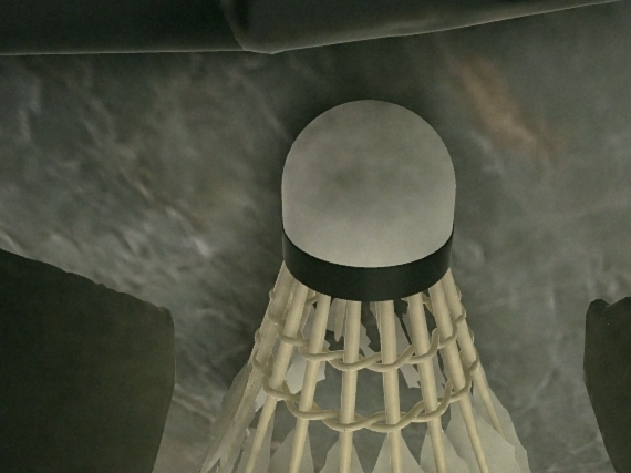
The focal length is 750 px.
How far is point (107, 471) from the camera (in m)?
0.084
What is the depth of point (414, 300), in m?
0.111
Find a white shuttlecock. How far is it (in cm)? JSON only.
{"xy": [366, 202], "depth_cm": 10.1}
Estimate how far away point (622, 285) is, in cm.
14.8
